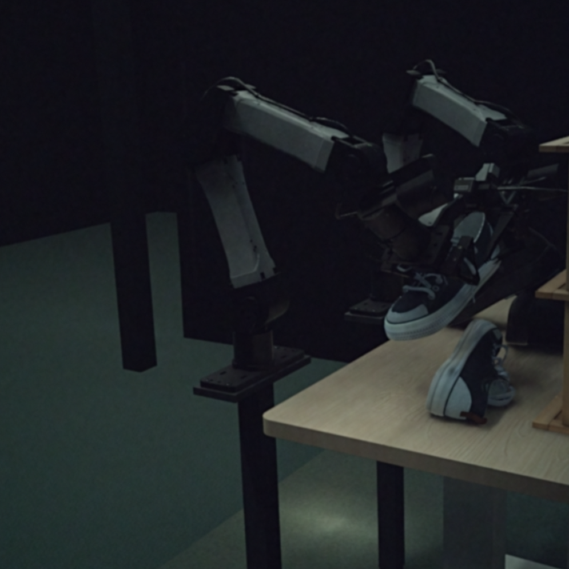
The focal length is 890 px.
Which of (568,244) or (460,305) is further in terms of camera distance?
(460,305)

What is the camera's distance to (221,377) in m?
1.359

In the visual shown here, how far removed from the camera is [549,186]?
54.88 inches

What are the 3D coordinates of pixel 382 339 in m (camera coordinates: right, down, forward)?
(0.196, 0.111, 1.784)

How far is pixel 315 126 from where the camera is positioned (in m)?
1.257

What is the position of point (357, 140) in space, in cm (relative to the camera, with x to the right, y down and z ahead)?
(10.4, -20.4, 126.3)

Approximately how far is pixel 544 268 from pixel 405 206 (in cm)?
42.5

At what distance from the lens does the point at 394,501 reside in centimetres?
185.3

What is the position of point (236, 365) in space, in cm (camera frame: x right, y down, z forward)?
(-7.5, 12.6, 139.0)

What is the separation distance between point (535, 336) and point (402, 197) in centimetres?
43.9

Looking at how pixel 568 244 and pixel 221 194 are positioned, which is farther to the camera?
pixel 221 194

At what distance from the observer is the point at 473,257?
4.246ft

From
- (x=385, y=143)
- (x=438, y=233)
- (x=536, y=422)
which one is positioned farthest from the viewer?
(x=385, y=143)

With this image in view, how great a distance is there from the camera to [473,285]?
1.313m

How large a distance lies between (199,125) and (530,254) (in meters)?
0.617

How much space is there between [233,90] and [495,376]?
21.89 inches

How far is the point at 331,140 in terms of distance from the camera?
1228 millimetres

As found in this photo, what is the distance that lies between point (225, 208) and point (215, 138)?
10.7 centimetres

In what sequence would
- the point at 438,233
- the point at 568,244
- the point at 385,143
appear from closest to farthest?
the point at 568,244, the point at 438,233, the point at 385,143

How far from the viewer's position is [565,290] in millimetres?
1132

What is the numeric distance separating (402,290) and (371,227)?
0.540 m

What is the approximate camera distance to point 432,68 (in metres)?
1.600

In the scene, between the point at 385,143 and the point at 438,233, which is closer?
the point at 438,233
